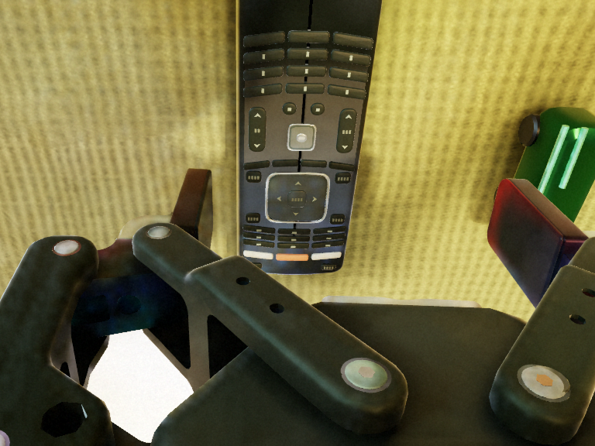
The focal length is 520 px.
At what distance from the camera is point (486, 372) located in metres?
0.085

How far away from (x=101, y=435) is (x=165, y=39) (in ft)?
0.551

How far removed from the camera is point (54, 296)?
9.0 cm

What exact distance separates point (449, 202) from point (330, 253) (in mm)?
65

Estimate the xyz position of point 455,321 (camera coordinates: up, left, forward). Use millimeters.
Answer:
(-18, -29, 96)

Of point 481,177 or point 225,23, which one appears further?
point 481,177

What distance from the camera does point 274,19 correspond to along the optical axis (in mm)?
183

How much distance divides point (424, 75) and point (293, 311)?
0.538 feet

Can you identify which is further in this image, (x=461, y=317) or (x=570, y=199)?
(x=570, y=199)

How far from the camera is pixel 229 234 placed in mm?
259

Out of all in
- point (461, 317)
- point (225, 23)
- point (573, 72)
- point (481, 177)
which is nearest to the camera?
point (461, 317)

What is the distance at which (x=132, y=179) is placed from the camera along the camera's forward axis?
23.5 centimetres

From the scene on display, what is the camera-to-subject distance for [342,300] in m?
0.101

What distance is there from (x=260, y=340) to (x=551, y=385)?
0.136 feet

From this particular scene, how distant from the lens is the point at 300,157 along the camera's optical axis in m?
0.233

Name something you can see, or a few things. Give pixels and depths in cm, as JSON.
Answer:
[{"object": "black tv remote control", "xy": [298, 142], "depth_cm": 20.8}, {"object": "green toy", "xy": [586, 143], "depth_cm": 20.9}]

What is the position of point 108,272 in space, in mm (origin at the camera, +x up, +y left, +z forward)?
(-11, 40, 108)

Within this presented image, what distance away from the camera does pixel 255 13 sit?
0.181 metres
